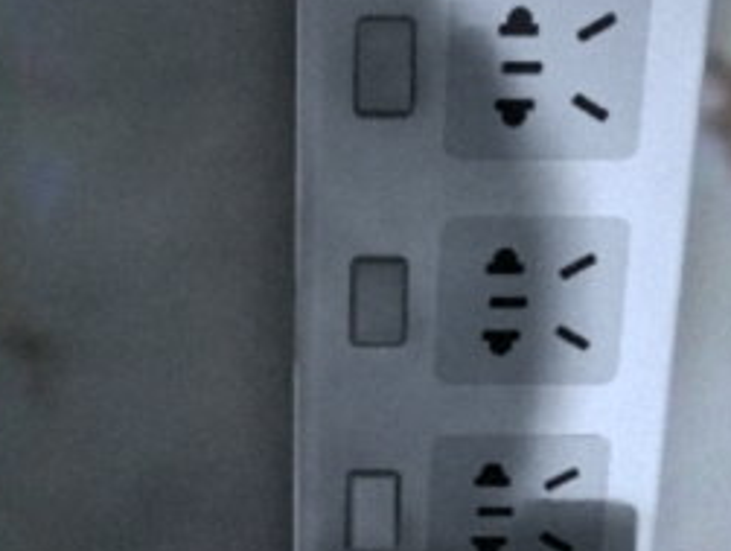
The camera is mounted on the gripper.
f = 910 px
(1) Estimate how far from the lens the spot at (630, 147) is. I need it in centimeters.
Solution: Roughly 16.9 centimeters from the viewpoint.
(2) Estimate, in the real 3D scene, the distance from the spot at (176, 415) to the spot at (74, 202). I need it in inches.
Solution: Close to 2.1 inches.
